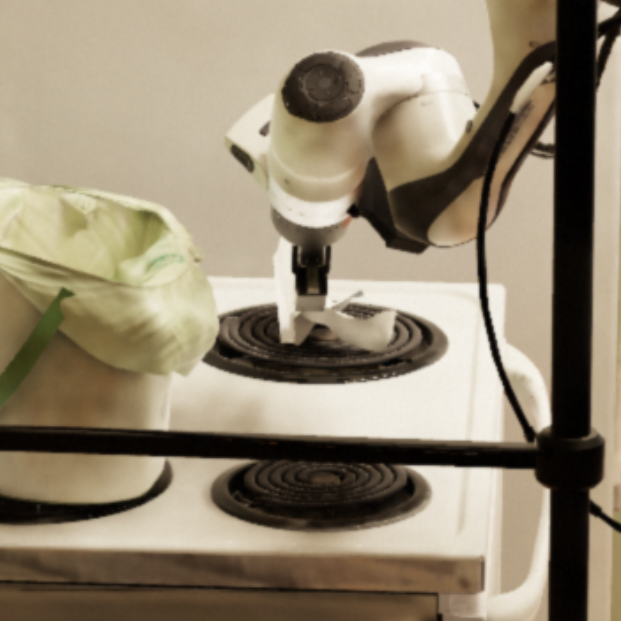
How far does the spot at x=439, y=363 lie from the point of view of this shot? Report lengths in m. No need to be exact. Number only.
4.3
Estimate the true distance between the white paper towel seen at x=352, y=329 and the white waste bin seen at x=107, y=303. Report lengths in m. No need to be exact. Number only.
0.5
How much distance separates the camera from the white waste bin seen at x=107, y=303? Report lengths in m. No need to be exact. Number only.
3.8
